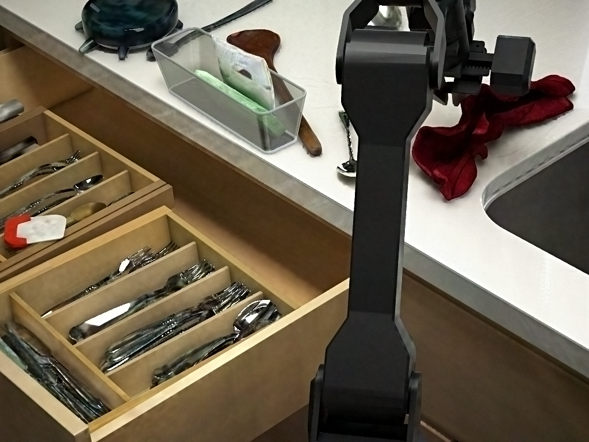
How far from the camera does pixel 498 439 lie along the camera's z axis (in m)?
1.60

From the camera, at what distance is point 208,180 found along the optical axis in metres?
2.04

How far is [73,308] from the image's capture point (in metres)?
1.75

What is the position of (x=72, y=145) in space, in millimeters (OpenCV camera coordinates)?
(-310, -106, 2063)

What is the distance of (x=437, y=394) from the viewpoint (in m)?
1.65

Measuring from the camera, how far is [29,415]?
1.49m

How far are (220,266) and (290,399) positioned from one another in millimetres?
223

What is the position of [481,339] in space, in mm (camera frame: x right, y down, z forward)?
(195, 124, 1544)

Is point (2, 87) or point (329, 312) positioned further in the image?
point (2, 87)

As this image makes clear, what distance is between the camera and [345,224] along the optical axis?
63.85 inches

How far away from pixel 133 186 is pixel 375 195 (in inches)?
33.00

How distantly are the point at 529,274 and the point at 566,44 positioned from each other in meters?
0.48

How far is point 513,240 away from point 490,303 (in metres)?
0.09

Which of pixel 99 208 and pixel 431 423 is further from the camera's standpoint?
pixel 99 208

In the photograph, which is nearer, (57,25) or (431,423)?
(431,423)

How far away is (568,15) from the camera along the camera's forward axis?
193.0 centimetres

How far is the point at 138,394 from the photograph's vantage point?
167.8 centimetres
